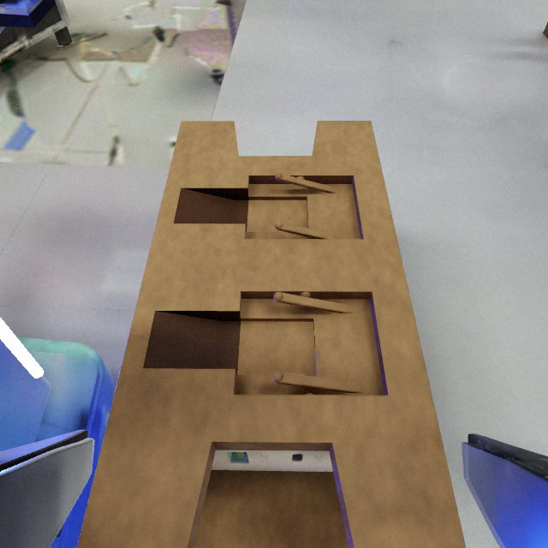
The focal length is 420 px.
Nearer to camera: point [327, 173], or point [372, 437]? Format: JSON
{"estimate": "point [372, 437]"}

Nearer to camera: point [279, 185], or point [148, 485]? Format: JSON
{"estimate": "point [148, 485]"}

Nearer to camera: point [437, 516], or point [178, 355]? Format: JSON
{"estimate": "point [437, 516]"}

Depth estimate for point [381, 241], please. I need it in centimeters. Format: JSON
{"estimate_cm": 11.4}

